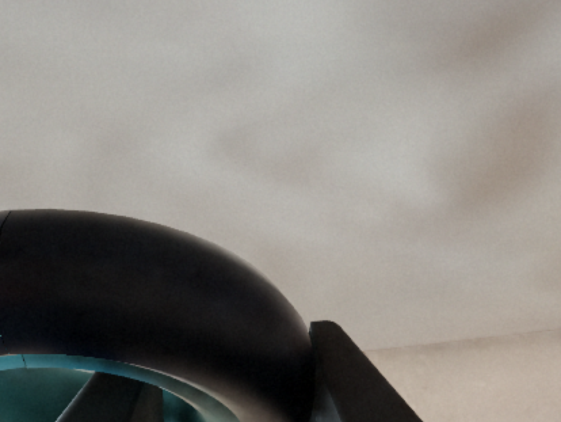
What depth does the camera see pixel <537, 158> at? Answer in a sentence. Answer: Pixel <537, 158> is at a depth of 47.0 cm.
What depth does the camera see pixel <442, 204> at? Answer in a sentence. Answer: Pixel <442, 204> is at a depth of 50.2 cm.
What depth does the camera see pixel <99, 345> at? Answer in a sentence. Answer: Pixel <99, 345> is at a depth of 8.4 cm.
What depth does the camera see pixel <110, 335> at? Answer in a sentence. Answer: Pixel <110, 335> is at a depth of 8.3 cm.
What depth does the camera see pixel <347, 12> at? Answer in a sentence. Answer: Pixel <347, 12> is at a depth of 36.6 cm.
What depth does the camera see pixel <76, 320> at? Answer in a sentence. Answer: Pixel <76, 320> is at a depth of 8.2 cm.
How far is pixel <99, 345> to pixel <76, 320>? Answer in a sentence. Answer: The vector from pixel <99, 345> to pixel <76, 320> has a length of 0.3 cm.
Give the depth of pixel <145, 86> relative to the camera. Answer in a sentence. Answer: Pixel <145, 86> lies at roughly 41.7 cm from the camera.
